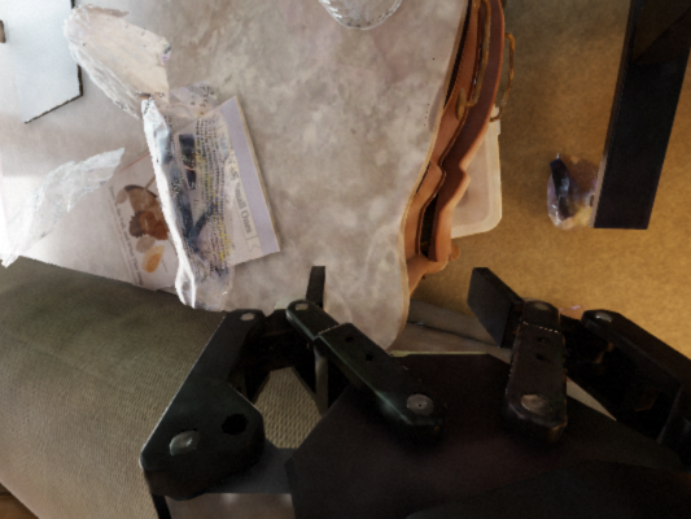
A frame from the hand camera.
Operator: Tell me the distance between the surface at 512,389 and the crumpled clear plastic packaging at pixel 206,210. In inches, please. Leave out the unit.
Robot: 11.2
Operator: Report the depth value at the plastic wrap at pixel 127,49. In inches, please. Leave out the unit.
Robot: 10.7
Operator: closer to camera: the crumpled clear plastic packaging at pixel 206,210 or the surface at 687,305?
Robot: crumpled clear plastic packaging at pixel 206,210
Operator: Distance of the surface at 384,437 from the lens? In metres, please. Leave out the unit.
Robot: 0.068
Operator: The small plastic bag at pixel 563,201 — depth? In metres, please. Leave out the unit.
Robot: 0.624
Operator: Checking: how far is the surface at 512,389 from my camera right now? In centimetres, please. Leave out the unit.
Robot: 7.5
